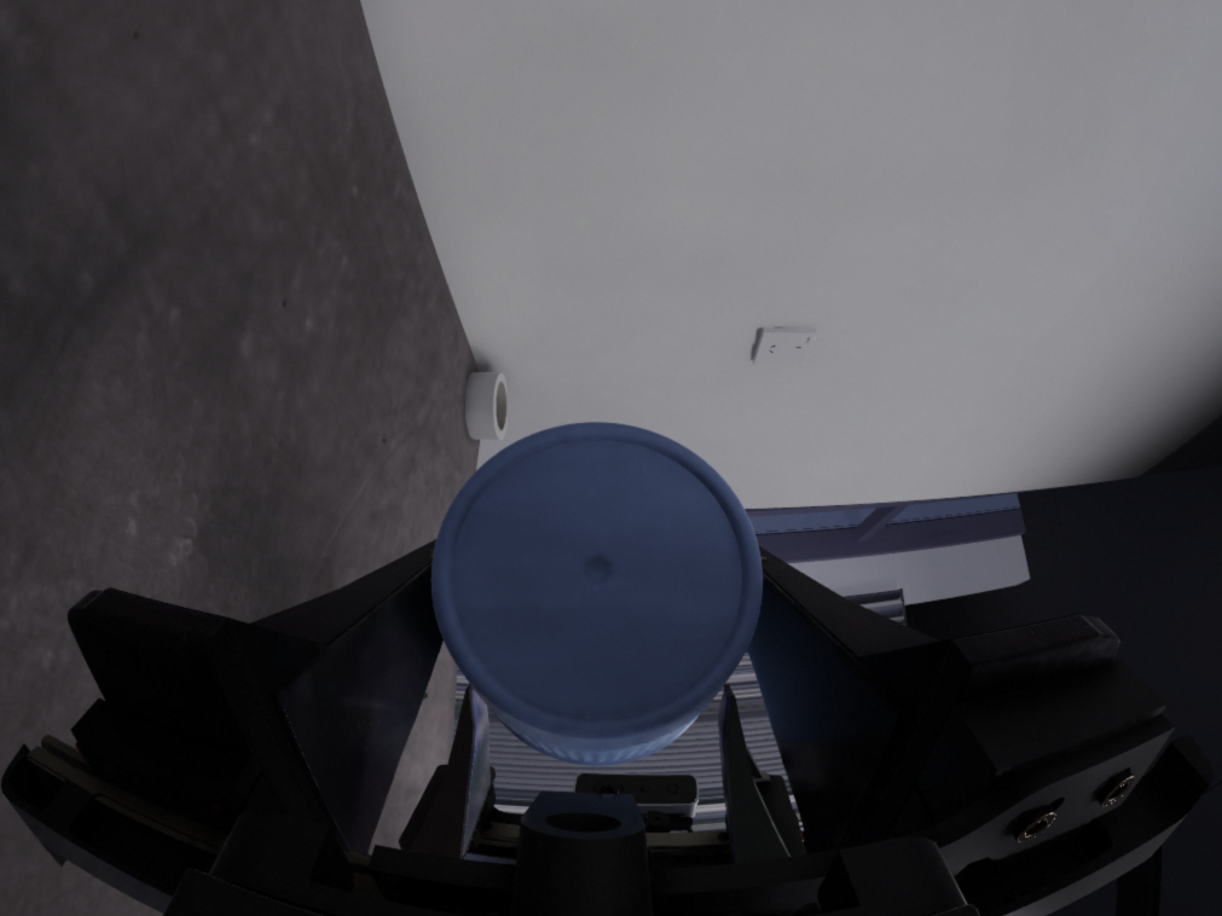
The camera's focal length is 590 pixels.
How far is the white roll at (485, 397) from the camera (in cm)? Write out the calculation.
Physical span ≈ 10.6 cm
Opposite edges: (485, 372), (485, 439)
Span in pixels = 439 - 372 = 67 px
Depth = focal length * physical span / span in pixels = 590 * 10.6 / 67 = 93.3 cm
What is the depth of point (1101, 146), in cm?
52.8
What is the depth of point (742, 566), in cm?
9.3
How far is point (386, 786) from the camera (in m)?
0.08
